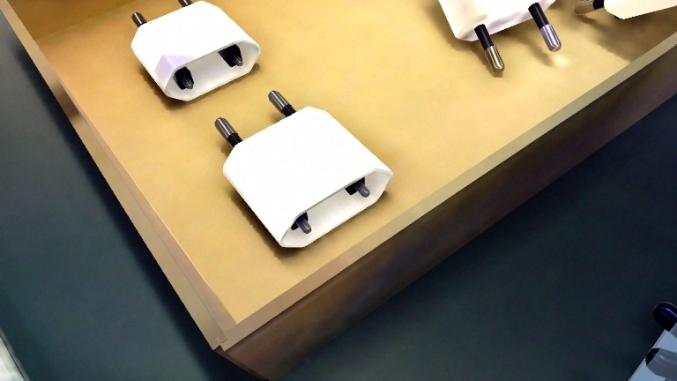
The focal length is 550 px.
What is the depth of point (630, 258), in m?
0.14
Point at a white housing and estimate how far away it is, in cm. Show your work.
Position in the image: (285, 183)
Edges: (255, 213), (352, 135)
Apparent span = sqrt((352 - 255)^2 + (213 - 135)^2) = 124 px
True span: about 3.4 cm
Distance = focal length * true span / apparent span = 550 * 3.4 / 124 = 15.1 cm
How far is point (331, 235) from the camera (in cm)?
14.5
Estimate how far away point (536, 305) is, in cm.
13.0
